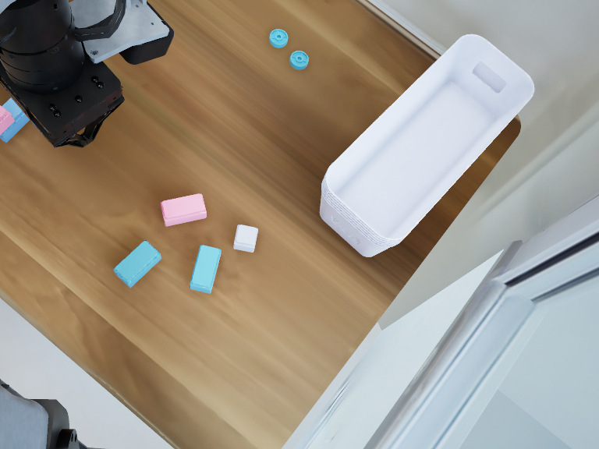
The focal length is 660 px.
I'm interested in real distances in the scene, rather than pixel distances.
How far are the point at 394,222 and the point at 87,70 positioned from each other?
31.3 cm

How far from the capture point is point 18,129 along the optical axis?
0.644 m

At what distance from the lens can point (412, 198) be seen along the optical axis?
0.657 m

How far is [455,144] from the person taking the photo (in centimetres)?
68.3

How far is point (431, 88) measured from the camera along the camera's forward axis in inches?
26.81

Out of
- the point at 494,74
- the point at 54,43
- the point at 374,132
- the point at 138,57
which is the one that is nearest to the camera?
the point at 54,43

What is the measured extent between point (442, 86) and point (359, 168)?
0.137 m

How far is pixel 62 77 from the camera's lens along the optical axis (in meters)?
0.474

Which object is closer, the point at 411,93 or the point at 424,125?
the point at 411,93

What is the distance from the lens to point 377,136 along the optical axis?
63.3cm

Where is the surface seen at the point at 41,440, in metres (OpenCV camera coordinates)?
(-0.158, 0.133, 0.407)

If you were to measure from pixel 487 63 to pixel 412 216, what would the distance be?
0.178 meters

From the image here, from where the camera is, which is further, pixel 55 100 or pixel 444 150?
pixel 444 150

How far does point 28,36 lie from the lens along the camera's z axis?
416mm

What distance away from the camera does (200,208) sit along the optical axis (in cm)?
62.5

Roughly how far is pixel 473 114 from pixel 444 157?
6.2cm

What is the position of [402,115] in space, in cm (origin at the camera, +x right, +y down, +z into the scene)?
(10.3, -10.8, 66.0)
